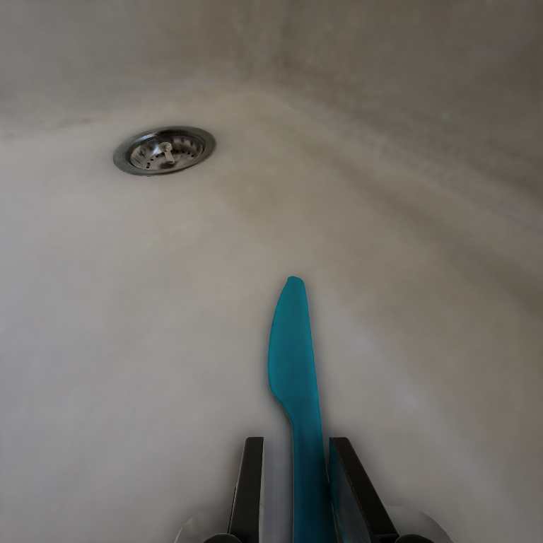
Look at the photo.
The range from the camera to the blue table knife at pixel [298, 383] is 0.106 m.
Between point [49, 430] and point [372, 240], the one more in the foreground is point [49, 430].
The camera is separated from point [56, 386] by 0.111 m.
